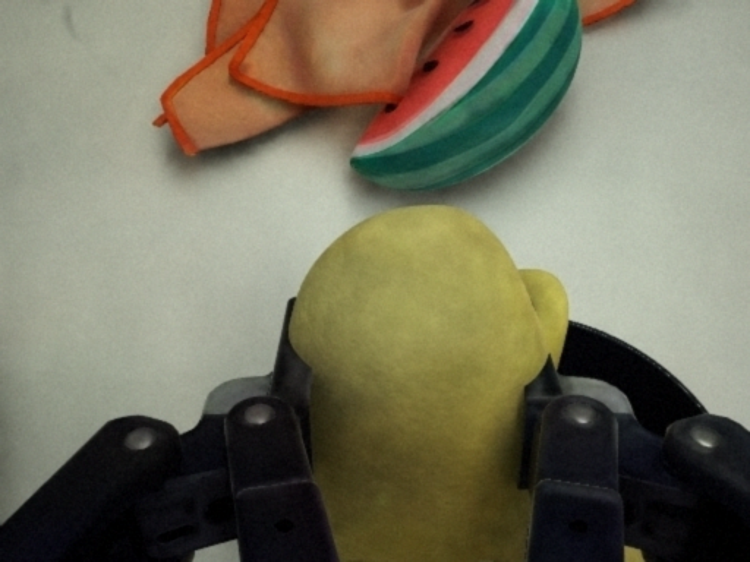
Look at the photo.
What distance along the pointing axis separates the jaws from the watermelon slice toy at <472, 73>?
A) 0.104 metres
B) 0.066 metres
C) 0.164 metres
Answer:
C)
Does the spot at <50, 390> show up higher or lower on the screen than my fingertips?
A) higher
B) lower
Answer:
B)
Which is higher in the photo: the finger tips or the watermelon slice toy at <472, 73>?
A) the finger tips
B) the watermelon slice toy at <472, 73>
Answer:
B)
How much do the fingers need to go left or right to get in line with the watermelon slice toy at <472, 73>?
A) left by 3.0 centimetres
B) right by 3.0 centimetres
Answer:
B)
